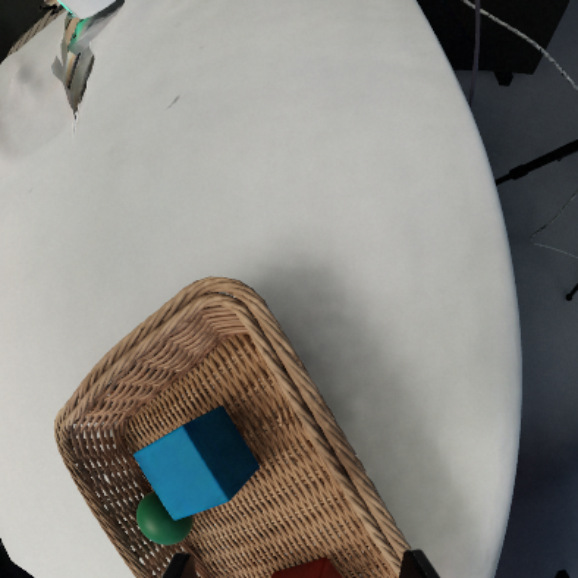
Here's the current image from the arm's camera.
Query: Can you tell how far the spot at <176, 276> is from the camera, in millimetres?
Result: 232 mm
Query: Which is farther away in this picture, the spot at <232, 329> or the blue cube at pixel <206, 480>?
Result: The spot at <232, 329>
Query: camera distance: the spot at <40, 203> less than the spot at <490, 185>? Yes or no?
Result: No
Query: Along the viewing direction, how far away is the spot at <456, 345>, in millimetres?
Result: 177 mm
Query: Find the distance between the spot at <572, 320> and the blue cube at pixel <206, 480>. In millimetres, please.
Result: 1094 mm
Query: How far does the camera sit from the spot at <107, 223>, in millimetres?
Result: 259 mm
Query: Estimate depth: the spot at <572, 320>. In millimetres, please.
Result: 740 mm
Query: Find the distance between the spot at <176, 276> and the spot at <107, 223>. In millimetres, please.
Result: 97 mm
